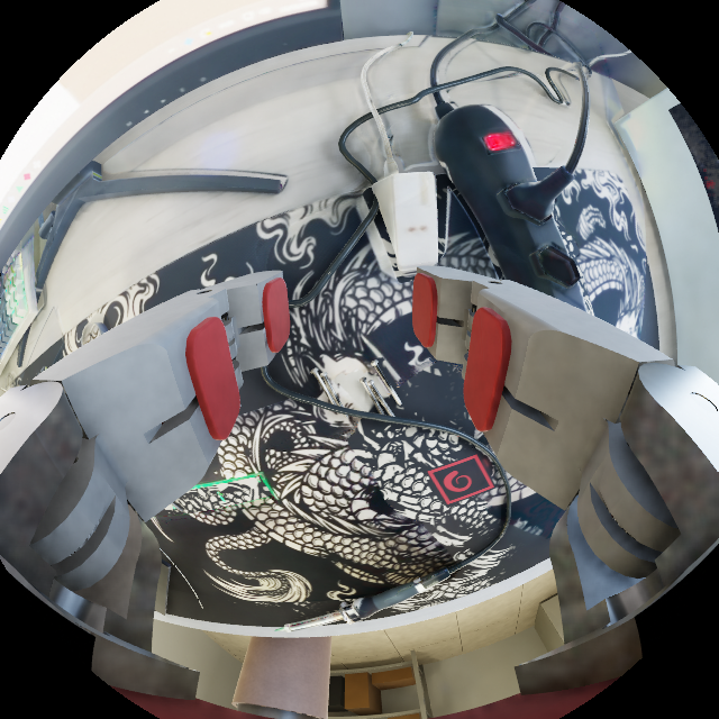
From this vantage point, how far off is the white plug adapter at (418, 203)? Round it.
approx. 6 in
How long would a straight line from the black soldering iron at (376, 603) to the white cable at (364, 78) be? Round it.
approx. 17 in
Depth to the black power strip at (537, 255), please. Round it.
approx. 5 in
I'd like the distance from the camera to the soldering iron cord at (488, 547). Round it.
approx. 8 in
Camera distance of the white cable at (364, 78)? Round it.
approx. 5 in
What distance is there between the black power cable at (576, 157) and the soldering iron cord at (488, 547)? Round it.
approx. 12 in
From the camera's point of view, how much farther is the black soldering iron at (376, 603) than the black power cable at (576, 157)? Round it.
approx. 5 in
